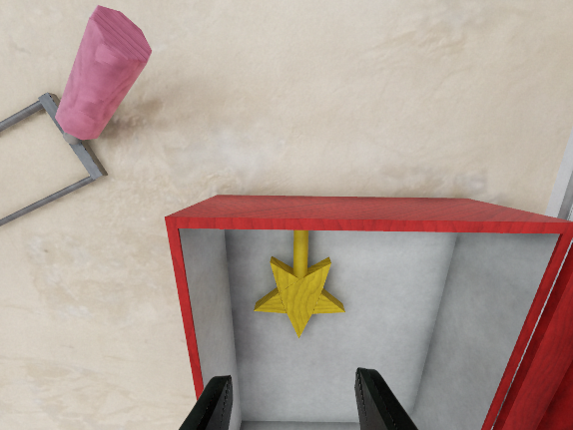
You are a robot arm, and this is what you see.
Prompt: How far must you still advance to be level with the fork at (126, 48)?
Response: 0.007 m

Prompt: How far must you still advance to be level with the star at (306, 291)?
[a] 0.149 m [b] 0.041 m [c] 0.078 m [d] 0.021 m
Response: c

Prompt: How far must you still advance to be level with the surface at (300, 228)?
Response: 0.016 m

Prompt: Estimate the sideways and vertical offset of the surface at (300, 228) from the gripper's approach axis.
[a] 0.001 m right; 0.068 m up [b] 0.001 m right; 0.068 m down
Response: a

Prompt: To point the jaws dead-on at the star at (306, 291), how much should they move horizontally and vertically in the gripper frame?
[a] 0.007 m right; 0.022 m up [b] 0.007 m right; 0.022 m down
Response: a

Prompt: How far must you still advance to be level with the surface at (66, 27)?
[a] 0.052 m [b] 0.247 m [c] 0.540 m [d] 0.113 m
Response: a

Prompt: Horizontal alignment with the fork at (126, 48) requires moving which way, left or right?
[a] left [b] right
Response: a

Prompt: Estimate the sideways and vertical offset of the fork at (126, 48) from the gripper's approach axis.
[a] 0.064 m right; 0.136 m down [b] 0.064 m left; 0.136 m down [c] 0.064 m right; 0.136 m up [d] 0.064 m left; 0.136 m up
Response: d

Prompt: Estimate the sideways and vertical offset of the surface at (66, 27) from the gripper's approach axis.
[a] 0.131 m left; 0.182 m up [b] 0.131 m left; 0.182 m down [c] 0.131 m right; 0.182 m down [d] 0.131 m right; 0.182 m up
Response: a

